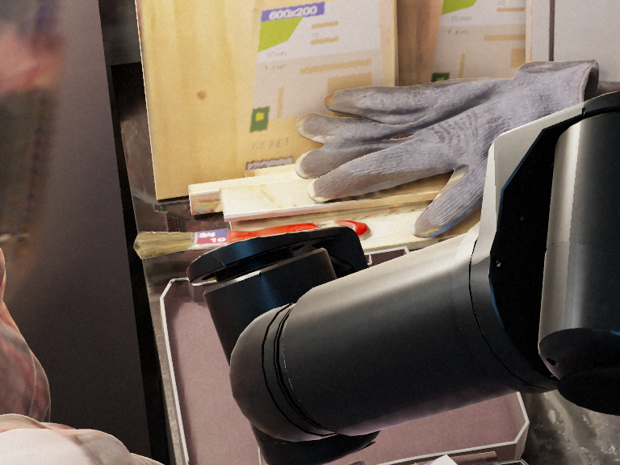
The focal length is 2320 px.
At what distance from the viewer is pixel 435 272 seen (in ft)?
3.803

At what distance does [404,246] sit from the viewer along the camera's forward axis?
1.741 m

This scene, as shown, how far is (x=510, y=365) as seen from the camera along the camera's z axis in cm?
112.7

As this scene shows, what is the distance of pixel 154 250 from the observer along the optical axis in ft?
5.699

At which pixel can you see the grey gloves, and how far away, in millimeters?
(446,135), 1745 millimeters

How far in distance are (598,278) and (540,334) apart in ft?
0.143

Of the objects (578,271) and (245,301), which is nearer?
(578,271)

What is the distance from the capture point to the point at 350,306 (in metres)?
1.205

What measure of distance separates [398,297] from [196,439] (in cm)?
51.1

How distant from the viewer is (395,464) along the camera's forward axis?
1606 mm

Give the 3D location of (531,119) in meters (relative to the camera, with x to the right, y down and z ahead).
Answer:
(0.165, -0.084, 1.730)

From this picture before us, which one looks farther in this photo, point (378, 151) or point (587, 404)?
point (378, 151)

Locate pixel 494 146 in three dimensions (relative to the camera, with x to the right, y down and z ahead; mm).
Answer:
(92, -43, 1156)

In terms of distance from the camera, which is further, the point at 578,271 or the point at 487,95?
the point at 487,95

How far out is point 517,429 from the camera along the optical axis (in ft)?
5.430

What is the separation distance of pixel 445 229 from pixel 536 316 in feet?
1.956

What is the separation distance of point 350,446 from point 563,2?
1.801ft

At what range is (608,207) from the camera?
1.077 m
